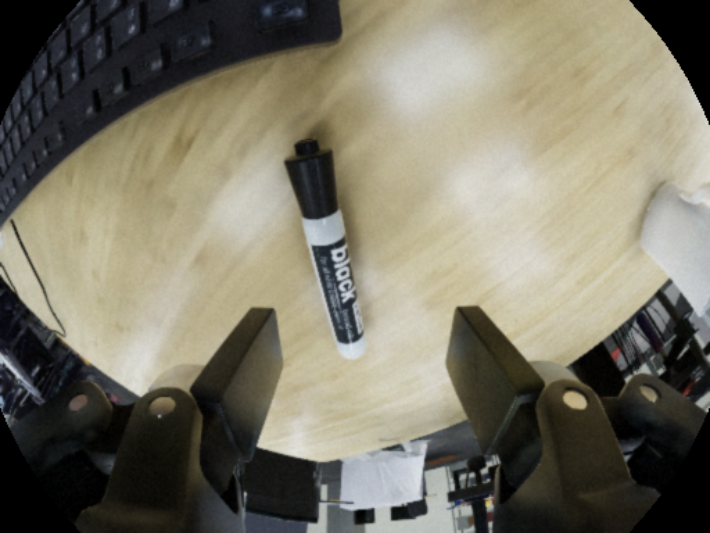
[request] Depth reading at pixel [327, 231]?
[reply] 10.0 centimetres
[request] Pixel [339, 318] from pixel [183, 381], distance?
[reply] 9.1 centimetres
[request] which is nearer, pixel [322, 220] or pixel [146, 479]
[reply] pixel [146, 479]
